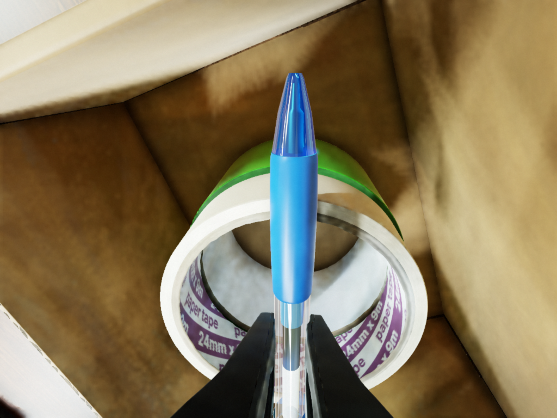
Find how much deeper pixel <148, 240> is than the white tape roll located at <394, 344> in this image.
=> ~3.3 centimeters.
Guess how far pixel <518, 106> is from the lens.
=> ~6.6 centimeters.
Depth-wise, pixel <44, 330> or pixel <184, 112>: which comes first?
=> Pixel <44, 330>.
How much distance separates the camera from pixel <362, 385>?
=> ~5.7 centimeters.
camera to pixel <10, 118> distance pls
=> ~9.0 centimeters.
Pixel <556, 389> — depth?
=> ~8.7 centimeters.
